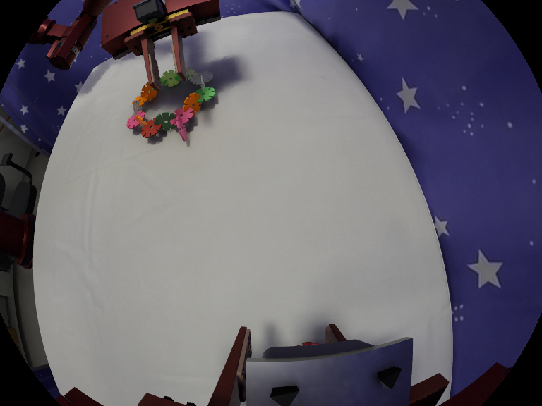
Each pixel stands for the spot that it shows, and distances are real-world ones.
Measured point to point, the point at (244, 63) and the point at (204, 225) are 27.7 centimeters apart.
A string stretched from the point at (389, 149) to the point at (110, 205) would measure 36.7 centimeters.
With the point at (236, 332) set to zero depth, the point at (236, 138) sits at 6.8 centimeters.
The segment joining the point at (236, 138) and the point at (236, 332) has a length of 20.9 centimeters.
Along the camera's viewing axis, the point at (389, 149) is 22.1 centimeters out.
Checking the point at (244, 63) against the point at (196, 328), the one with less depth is the point at (196, 328).
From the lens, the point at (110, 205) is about 20.3 centimeters away.
